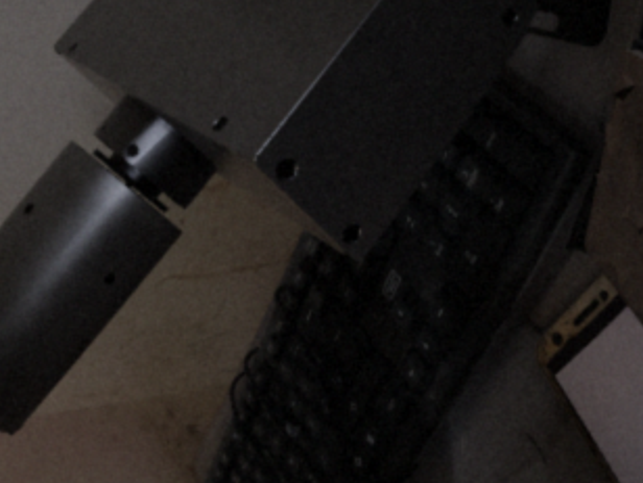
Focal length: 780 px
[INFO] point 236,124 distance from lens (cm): 17.0
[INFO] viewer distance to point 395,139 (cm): 18.1
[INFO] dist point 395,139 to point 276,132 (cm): 3.3
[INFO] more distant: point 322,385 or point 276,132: point 322,385
